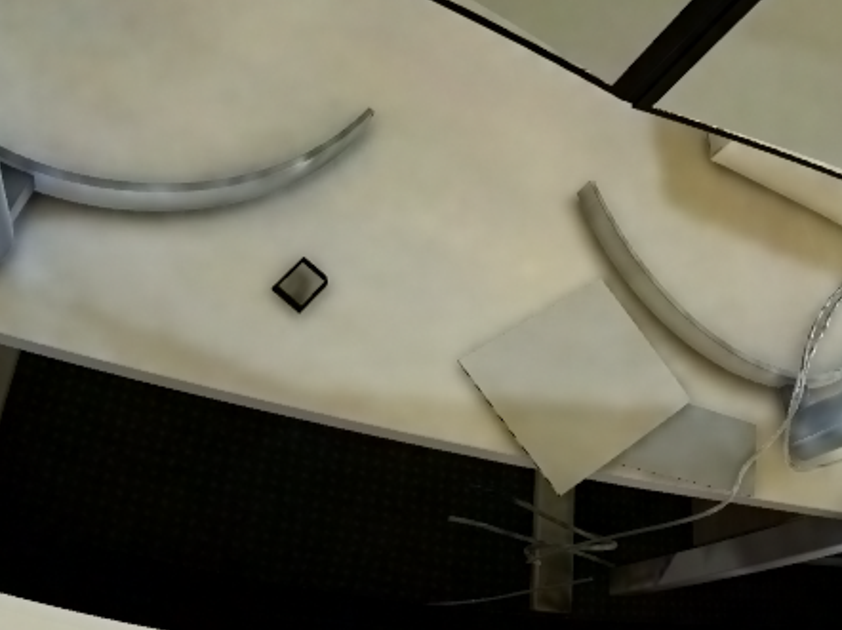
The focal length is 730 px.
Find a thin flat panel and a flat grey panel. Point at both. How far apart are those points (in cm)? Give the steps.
Thin flat panel: pixel (597, 389), depth ≈ 52.5 cm
Flat grey panel: pixel (703, 459), depth ≈ 54.7 cm
Difference across the image ≈ 10.6 cm
Depth difference = 54.7 - 52.5 = 2.2 cm
Straight-line distance = √(difference across the image² + depth difference²) = √(10.6² + 2.2²) = 10.8 cm
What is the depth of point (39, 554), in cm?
98.6
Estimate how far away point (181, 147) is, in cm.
46.1
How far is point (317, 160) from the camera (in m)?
0.48
